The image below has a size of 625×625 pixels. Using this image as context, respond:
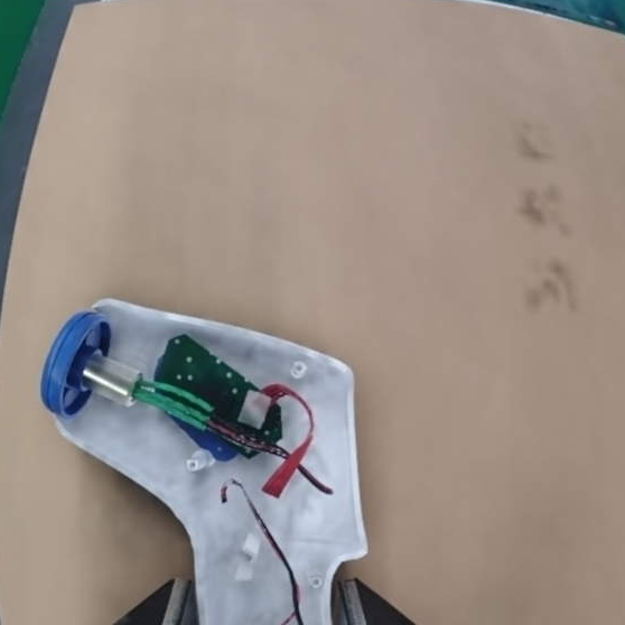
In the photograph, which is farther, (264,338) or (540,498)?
(540,498)

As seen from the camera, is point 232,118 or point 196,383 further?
point 232,118

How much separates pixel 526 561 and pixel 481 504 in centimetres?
3.0

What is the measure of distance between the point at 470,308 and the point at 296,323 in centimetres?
6.2

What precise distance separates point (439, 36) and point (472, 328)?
139 millimetres

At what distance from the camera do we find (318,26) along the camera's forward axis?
0.627 feet

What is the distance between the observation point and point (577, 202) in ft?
0.586

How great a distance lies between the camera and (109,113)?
0.173m

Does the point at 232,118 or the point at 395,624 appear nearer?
the point at 395,624

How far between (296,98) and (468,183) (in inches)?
2.99

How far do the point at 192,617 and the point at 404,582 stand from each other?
7.0 cm

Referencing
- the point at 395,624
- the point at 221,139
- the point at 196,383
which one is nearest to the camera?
the point at 395,624

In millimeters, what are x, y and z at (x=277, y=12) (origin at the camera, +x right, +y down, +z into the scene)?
(-14, -138, 192)

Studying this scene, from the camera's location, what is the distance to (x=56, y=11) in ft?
0.644

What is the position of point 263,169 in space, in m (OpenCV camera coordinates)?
(-0.017, -0.052, 0.170)

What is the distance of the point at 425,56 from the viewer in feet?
0.626

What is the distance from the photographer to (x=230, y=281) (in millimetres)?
159

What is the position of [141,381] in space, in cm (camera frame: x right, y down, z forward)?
(-4.4, 1.8, 11.9)

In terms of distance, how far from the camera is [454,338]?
160mm

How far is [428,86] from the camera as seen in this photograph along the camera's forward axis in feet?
0.611

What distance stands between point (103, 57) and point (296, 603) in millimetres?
222

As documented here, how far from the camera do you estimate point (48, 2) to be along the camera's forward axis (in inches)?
7.81

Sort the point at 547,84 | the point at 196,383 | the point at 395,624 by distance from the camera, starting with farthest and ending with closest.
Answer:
the point at 547,84
the point at 196,383
the point at 395,624
